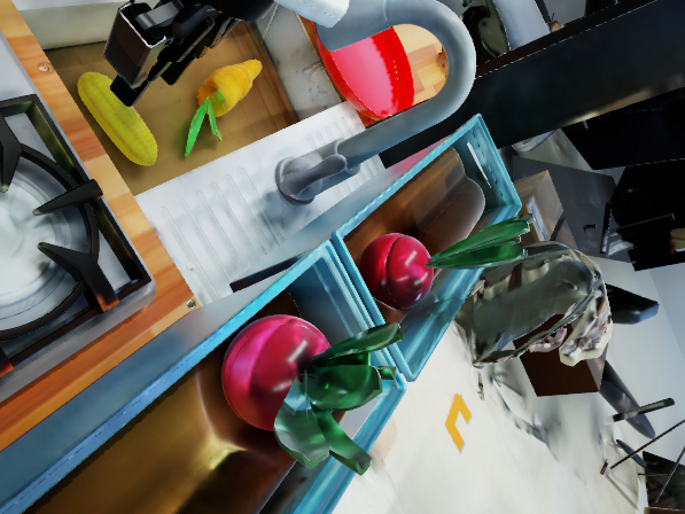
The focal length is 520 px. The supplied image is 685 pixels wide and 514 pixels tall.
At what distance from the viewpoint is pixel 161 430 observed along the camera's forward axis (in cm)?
20.9

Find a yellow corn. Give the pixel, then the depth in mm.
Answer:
(96, 92), 442 mm

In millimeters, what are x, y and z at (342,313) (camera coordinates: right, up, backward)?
(0, -30, -280)

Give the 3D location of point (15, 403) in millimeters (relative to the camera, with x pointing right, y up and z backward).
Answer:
(-181, -81, -295)

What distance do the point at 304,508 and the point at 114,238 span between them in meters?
0.206

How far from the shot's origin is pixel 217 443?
0.761 feet

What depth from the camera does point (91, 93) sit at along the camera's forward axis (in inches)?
17.45

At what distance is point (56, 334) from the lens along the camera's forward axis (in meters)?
0.294

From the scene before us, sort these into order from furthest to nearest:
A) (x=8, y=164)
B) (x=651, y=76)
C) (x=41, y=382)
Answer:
(x=651, y=76) > (x=41, y=382) > (x=8, y=164)

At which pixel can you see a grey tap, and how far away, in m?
[373, 16], 0.360 m

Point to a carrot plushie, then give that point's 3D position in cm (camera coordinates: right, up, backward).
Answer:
[231, 86], at (-11.9, 18.4, -55.1)

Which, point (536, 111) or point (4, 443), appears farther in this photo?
point (536, 111)

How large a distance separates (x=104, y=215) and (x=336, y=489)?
21.8 centimetres

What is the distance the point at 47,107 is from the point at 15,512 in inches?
10.60

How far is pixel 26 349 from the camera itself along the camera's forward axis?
281mm

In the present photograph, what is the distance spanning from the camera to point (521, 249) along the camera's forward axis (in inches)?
11.03

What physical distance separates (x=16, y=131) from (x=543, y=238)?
77.13 inches

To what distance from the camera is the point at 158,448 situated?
0.678 feet

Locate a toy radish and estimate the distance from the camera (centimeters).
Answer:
[403,272], 32.8 centimeters

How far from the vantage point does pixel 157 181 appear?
1.646ft

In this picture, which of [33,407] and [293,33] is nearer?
[33,407]
